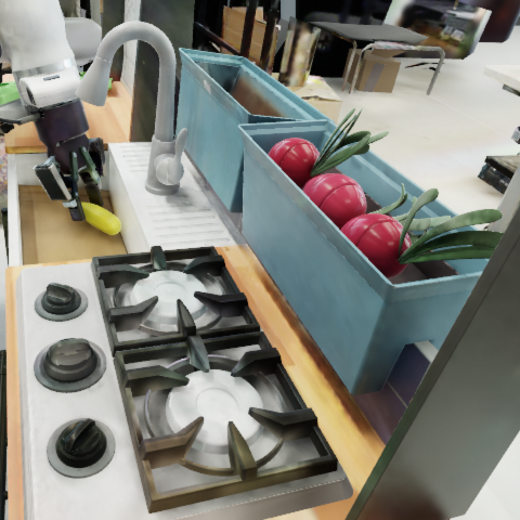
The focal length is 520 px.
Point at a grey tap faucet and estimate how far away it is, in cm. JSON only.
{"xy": [95, 78], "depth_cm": 61.6}
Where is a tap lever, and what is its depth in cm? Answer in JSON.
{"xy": [164, 170], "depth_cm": 67.0}
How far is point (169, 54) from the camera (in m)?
0.63
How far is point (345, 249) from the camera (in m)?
0.36
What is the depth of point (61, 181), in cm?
73.5
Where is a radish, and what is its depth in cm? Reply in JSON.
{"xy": [365, 229], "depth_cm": 36.6}
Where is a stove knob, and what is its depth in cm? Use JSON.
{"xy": [85, 444], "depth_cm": 35.5}
